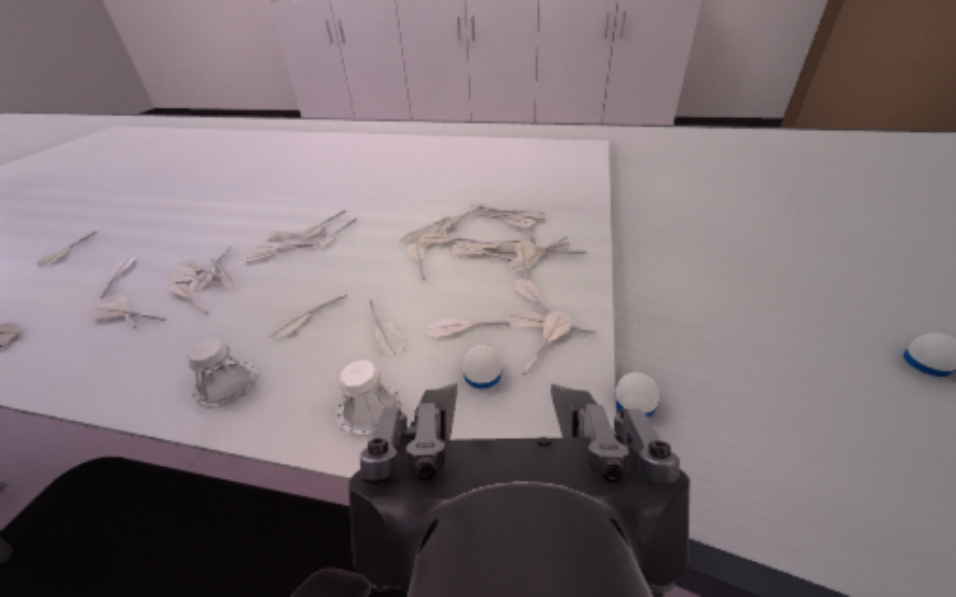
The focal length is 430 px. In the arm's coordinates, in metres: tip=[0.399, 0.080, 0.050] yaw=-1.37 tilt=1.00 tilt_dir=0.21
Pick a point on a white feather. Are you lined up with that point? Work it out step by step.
White feather: pixel (445, 327)
Going straight down, the gripper lands at: (504, 438)
Gap right in the picture ~ -0.044 m
Gap up in the picture ~ 0.102 m
Picture right, in the arm's axes = (cos(yaw), sin(yaw)) = (cos(-1.37), sin(-1.37)) = (0.199, -0.980)
Picture up, in the arm's axes = (-sin(yaw), cos(yaw)) = (0.980, 0.199)
Move = gap right * picture right + gap up * picture up = -0.044 * (0.199, -0.980) + 0.102 * (0.980, 0.199) = (0.091, 0.063) m
New position = tip + move = (0.399, 0.080) + (0.091, 0.063) = (0.490, 0.143) m
Length of the move = sqrt(0.091**2 + 0.063**2) = 0.111 m
Lined up (within 0.02 m)? 0.111 >= 0.02, so no
